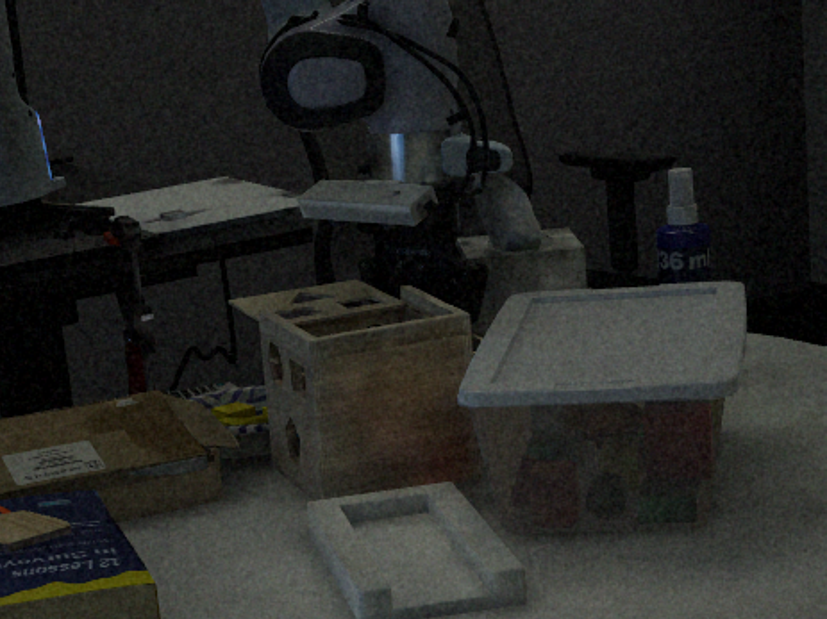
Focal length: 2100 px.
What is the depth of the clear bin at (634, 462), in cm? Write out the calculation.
Real size ≈ 17.0 cm
Opposite edges: (484, 463), (716, 462)
Size in pixels = √((716 - 484)² + (463 - 462)²) = 232 px
Distance from the camera = focal length · real size / size in pixels = 2100 · 17.0 / 232 = 153.9 cm
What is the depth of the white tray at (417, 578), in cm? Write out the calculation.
Real size ≈ 13.0 cm
Opposite edges: (327, 566), (501, 541)
Size in pixels = √((501 - 327)² + (566 - 541)²) = 176 px
Distance from the camera = focal length · real size / size in pixels = 2100 · 13.0 / 176 = 155.1 cm
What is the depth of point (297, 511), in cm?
171.0
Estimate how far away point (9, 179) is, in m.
2.13
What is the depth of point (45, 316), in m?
2.11
